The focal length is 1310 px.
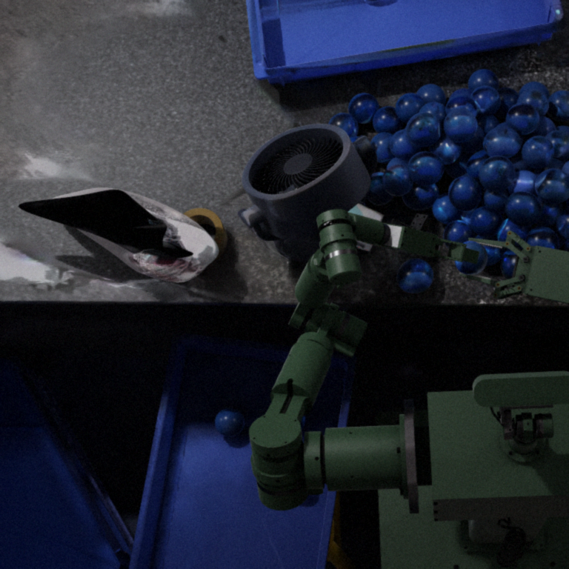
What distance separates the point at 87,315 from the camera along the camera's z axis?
11.454 ft

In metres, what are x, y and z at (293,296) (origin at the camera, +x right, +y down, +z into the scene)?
(0.019, 0.025, 2.663)

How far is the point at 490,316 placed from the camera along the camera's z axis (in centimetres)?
336.3

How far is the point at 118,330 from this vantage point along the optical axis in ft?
11.381

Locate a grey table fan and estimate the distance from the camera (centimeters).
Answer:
(307, 190), 240.8 centimeters

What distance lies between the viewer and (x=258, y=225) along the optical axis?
250.0 cm

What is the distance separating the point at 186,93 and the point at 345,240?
31.81 inches

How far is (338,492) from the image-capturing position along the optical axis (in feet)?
10.251

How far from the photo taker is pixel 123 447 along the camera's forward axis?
11.067 ft

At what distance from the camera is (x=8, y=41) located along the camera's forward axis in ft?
9.561

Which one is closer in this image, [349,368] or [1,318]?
[349,368]

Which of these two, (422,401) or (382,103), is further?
(422,401)

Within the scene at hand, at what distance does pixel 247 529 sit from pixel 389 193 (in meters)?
0.837

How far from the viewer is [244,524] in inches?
115.36

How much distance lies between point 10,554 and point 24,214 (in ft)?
2.594

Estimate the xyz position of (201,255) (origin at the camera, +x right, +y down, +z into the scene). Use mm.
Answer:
(-163, -56, 2582)

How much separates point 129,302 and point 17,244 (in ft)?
0.910

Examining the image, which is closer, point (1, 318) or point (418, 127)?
point (418, 127)
